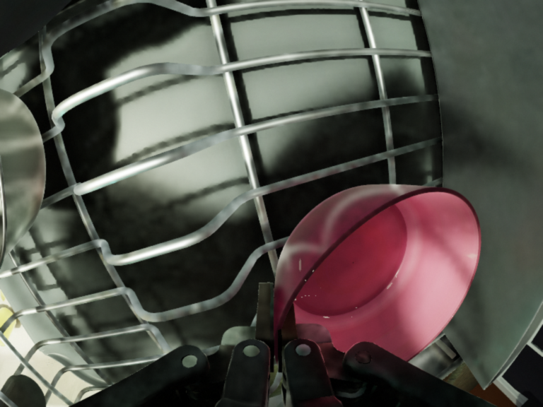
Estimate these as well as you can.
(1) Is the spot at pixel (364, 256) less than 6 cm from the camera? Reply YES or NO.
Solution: NO
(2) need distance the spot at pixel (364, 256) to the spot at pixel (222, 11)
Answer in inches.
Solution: 6.1 in
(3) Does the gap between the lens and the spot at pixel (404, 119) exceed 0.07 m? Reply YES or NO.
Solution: YES
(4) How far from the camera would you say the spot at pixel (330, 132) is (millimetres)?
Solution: 140 mm
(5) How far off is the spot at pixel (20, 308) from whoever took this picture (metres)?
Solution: 0.124 m
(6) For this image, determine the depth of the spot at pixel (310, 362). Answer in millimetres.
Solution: 63 mm
